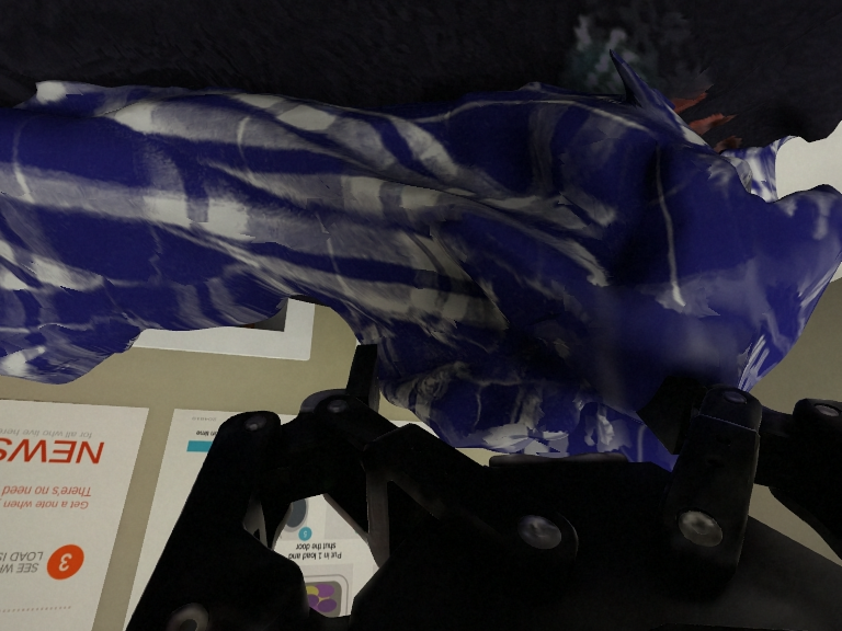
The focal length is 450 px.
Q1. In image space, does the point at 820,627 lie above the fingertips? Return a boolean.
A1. False.

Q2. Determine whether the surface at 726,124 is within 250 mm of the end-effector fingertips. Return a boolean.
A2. True

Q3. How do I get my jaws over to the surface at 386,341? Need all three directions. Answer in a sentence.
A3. The hand-frame displacement from the fingertips to the surface at 386,341 is 40 mm to the left, 2 mm up and 7 mm forward.

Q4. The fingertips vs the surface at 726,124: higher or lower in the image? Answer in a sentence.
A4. The fingertips are lower in the image.

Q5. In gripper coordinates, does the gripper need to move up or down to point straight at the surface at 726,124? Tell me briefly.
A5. Move the gripper up.

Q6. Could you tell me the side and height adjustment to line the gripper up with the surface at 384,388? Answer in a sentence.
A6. In its own frame, the gripper should go toward the surface at 384,388 by 42 mm to the left and 20 mm down.

